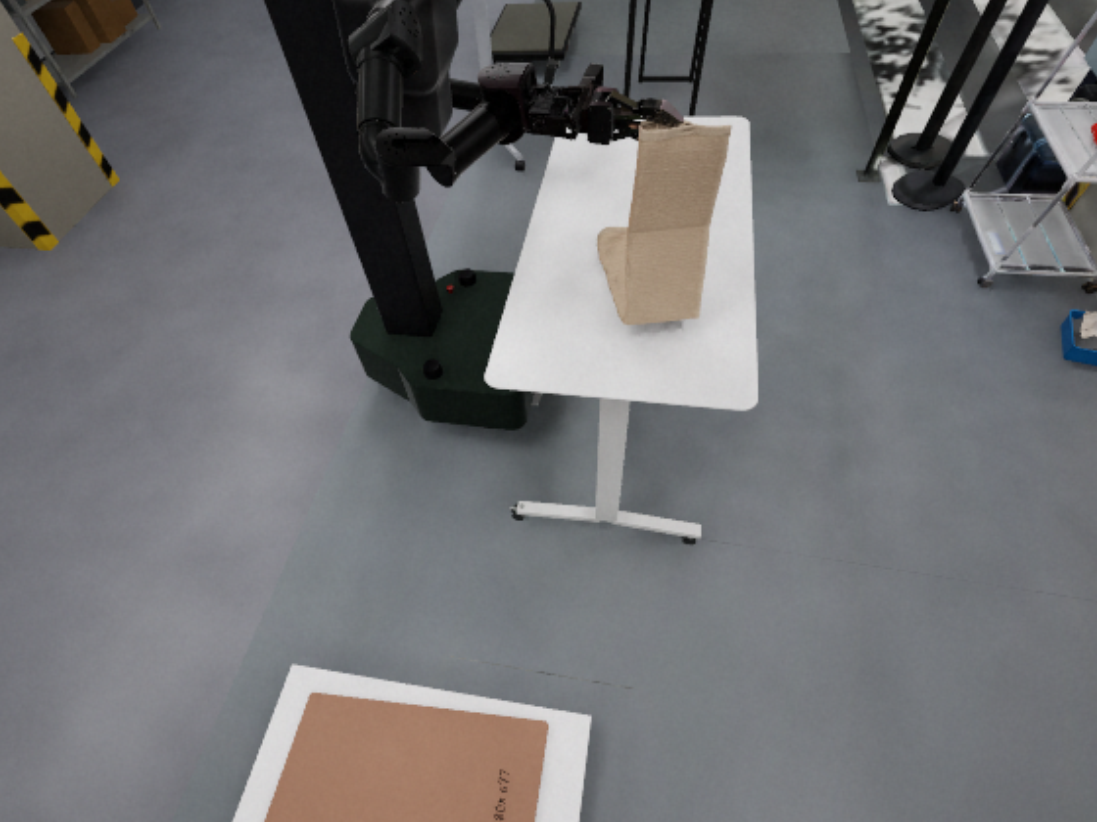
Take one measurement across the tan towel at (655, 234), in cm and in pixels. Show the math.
Real size ~ 40.2 cm
Opposite edges: (640, 324), (674, 123)
Apparent size = sqrt((674 - 640)**2 + (324 - 123)**2) = 204 px
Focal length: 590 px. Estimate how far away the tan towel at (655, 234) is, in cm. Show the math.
Distance from the camera = focal length * real size / apparent size = 590 * 40.2 / 204 = 116.3 cm
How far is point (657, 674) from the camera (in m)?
1.705
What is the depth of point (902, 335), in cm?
234.1
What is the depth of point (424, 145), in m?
1.067
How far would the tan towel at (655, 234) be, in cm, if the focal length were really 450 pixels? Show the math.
Distance from the camera = focal length * real size / apparent size = 450 * 40.2 / 204 = 88.7 cm
